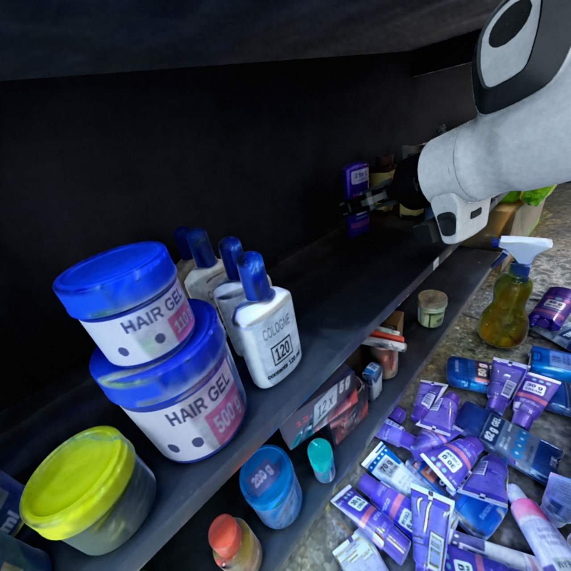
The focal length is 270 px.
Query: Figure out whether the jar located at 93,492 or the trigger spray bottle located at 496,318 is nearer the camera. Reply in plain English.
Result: Should be the jar.
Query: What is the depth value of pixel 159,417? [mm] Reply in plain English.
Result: 172 millimeters, roughly.
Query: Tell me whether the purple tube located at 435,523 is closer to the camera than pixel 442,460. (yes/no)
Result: yes
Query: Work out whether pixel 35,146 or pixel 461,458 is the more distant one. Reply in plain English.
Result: Pixel 461,458, I'd say.
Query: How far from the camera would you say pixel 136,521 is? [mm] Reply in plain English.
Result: It's roughly 176 millimeters from the lens.
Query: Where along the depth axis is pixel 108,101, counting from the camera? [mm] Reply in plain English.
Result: That's 287 millimeters.
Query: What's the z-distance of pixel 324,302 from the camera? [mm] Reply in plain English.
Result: About 360 millimeters.
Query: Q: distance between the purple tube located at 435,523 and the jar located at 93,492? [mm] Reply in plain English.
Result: About 363 millimeters, straight-line.
